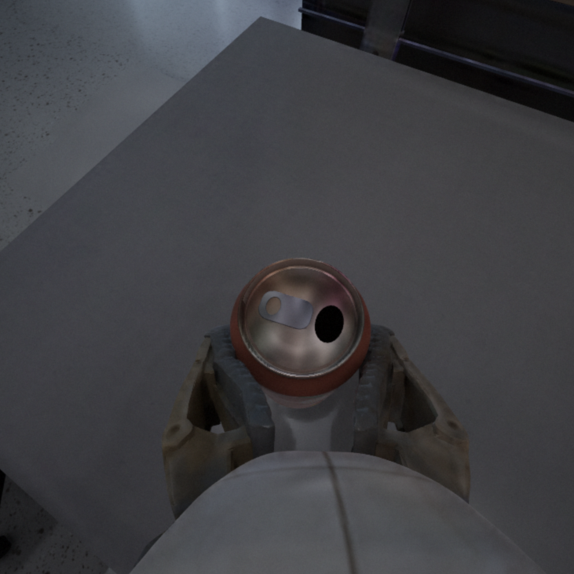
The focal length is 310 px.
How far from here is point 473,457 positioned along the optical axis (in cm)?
24.2

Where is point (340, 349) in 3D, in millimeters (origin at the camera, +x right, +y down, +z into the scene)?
(23, 27, 131)

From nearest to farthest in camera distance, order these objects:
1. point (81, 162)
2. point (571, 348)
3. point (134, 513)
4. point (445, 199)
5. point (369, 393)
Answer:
point (369, 393) → point (134, 513) → point (571, 348) → point (445, 199) → point (81, 162)

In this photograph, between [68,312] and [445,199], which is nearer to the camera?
[68,312]

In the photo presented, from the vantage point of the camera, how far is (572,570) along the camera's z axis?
21.5 centimetres

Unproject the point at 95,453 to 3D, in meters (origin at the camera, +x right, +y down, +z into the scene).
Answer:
(-0.152, 0.132, 0.240)

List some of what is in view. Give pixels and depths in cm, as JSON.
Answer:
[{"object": "orange red soda can", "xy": [289, 339], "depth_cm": 13.3}]

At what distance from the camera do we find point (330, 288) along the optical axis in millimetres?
143

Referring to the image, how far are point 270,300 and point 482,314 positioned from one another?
0.243 metres

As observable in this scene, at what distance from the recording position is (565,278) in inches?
12.06

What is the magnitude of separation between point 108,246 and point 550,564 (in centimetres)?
44.9

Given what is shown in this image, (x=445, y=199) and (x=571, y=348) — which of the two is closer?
(x=571, y=348)

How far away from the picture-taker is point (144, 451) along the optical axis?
241 millimetres

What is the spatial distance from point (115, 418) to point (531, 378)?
354 millimetres

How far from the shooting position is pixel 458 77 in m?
0.802

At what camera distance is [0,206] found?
1383mm

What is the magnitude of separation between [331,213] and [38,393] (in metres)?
0.320

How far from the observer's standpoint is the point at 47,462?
237 millimetres
